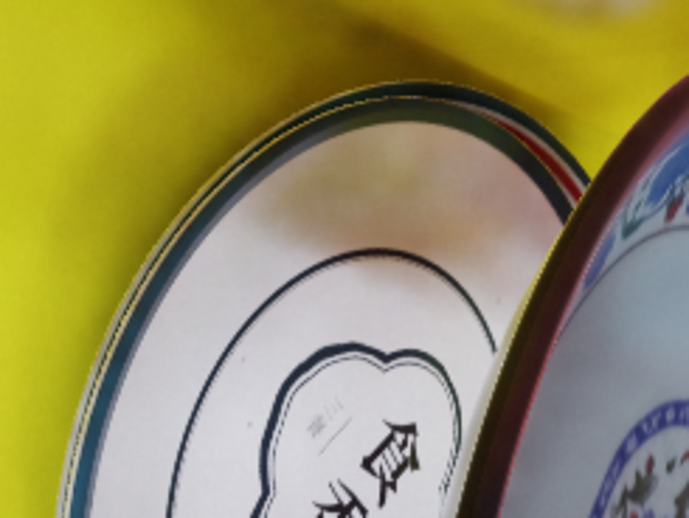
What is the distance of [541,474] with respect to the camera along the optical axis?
4.53 inches

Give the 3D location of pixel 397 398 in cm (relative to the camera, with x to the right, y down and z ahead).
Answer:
(1.4, 3.5, 24.3)

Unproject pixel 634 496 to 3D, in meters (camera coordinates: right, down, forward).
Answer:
(0.041, 0.033, 0.133)

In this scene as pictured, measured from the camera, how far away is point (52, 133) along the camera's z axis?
0.639 ft

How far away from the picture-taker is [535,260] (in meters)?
0.269

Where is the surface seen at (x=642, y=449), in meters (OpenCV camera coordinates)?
(0.042, 0.027, 0.134)

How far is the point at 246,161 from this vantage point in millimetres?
189

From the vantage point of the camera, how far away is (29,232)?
19.3 centimetres

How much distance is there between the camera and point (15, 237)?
19.1 cm

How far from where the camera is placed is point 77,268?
19.9 cm

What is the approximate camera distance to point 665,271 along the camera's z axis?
13.6cm

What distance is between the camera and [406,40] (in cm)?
25.2
